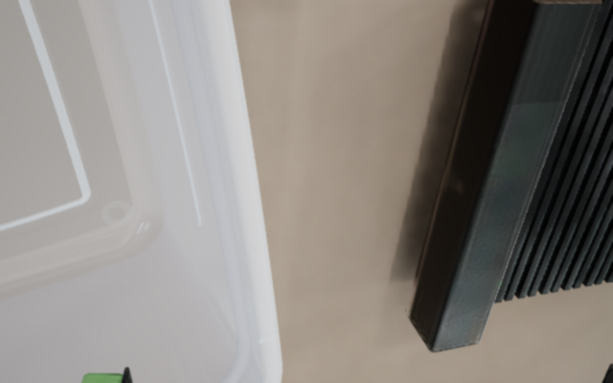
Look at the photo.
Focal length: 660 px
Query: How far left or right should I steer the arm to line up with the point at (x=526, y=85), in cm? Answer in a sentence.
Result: Seen from the wrist camera, the point at (x=526, y=85) is offset from the fingertips by 7.2 centimetres to the right.
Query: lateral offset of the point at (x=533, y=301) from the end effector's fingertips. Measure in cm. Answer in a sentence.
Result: Laterally, the point at (x=533, y=301) lies away from the gripper tips by 13.4 centimetres to the right.
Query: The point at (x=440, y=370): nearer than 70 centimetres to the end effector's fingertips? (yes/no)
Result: yes
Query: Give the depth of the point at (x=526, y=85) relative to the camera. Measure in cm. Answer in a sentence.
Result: The camera is separated from the point at (x=526, y=85) by 25.1 centimetres.
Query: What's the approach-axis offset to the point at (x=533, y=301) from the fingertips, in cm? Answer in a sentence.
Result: The remaining forward travel before the fingers are even with the point at (x=533, y=301) is 21.8 centimetres.
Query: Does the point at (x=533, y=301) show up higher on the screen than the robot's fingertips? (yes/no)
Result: Yes.
